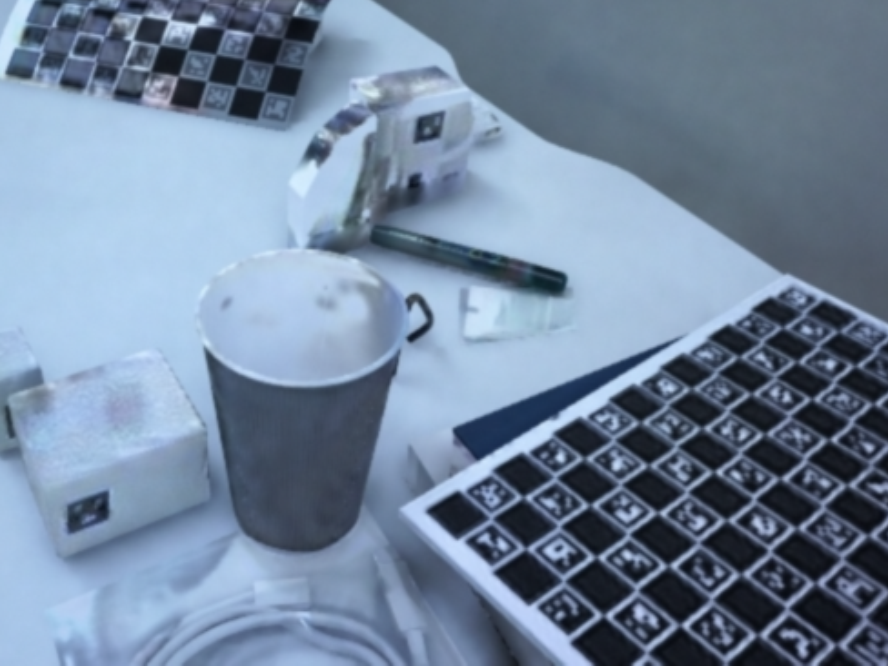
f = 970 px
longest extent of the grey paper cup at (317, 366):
6 inches
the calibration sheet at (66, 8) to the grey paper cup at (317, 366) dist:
22 inches
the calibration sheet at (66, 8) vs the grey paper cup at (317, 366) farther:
the calibration sheet
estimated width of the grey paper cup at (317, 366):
3 inches
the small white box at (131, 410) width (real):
4 inches
